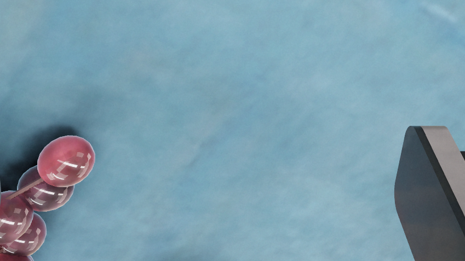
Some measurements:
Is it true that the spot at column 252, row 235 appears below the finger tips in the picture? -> Yes.
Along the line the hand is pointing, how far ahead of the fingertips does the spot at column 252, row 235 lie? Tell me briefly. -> Close to 13.5cm.
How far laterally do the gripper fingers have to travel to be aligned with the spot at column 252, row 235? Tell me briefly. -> From here, 3.3cm right.
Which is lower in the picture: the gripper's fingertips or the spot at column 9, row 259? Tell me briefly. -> The spot at column 9, row 259 is lower in the picture.
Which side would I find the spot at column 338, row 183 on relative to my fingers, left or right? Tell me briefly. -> Confirmed: right.
